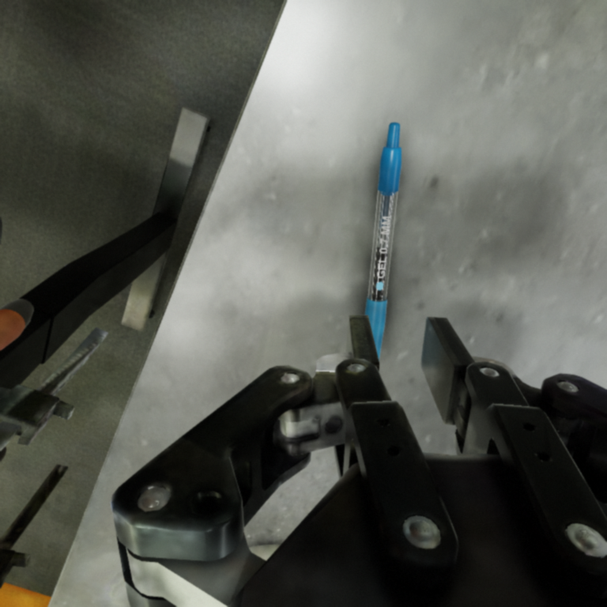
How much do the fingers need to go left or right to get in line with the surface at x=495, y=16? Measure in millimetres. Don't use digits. forty-nine millimetres to the right
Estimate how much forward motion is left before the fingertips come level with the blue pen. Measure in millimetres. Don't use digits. seventy millimetres
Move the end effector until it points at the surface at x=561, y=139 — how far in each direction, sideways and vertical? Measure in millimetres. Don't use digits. eighty-nine millimetres to the right / sixty-eight millimetres up
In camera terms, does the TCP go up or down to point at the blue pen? up
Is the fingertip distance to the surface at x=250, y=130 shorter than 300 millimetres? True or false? true
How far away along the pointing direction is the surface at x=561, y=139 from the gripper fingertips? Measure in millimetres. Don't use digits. eighty-six millimetres
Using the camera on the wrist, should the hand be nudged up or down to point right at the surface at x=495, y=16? up
